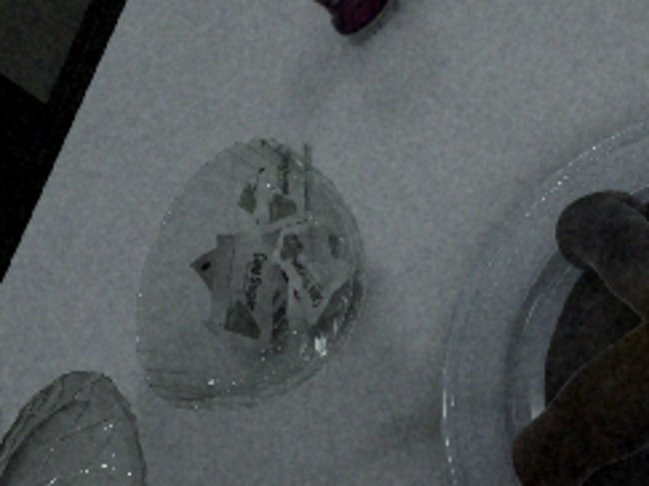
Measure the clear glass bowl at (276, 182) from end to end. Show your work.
True size ≈ 12.2 cm
Endpoints: (252, 139), (252, 407)
Apparent size = 407 - 139 = 268 px
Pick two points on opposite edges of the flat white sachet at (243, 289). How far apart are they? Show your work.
True size ≈ 5.4 cm
Endpoints: (236, 343), (251, 240)
Apparent size = √((251 - 236)² + (343 - 240)²) = 104 px
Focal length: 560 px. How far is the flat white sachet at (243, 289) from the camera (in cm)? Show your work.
Depth = focal length · true size / apparent size = 560 · 5.4 / 104 = 29.1 cm
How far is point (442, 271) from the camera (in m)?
0.24
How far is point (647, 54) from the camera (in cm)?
21.6
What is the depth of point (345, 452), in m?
0.25
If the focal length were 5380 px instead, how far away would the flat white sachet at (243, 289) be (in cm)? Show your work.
Depth = focal length · true size / apparent size = 5380 · 5.4 / 104 = 279.3 cm
